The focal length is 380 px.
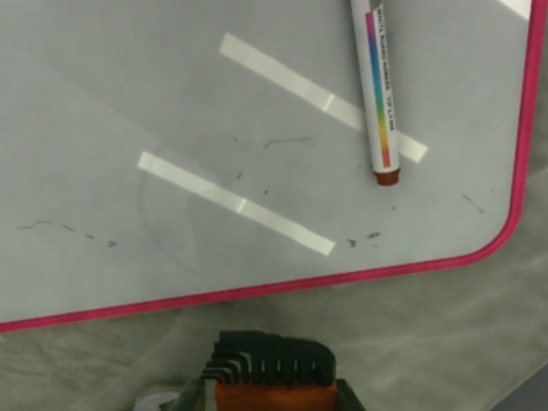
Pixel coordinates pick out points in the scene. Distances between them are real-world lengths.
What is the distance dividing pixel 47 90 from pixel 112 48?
31 millimetres

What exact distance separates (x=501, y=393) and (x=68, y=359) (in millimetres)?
249

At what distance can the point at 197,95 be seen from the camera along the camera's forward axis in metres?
0.148

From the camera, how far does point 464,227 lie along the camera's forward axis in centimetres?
17.7

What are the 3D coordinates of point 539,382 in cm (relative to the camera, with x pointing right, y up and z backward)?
(17.7, -11.8, -25.9)

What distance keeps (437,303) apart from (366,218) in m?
0.068

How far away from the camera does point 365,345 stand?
0.686 feet

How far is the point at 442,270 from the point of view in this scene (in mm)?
192

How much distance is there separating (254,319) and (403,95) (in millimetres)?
129

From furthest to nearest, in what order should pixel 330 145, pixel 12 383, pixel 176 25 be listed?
pixel 12 383
pixel 330 145
pixel 176 25

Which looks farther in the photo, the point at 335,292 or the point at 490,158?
the point at 335,292

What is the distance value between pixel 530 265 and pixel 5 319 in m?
0.262

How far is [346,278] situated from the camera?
18.3 centimetres

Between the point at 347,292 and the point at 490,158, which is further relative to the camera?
the point at 347,292

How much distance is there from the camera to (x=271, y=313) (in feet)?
0.649

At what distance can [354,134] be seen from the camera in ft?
0.516

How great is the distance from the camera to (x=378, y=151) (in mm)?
151

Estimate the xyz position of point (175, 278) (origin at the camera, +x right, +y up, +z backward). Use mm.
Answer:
(-47, -35, -180)

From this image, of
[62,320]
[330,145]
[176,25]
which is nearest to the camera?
[176,25]

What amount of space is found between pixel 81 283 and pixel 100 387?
74 mm

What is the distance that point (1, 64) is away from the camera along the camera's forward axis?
0.140 meters

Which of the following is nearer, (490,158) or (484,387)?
(490,158)

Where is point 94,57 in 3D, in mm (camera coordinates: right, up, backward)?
(-67, 55, -141)
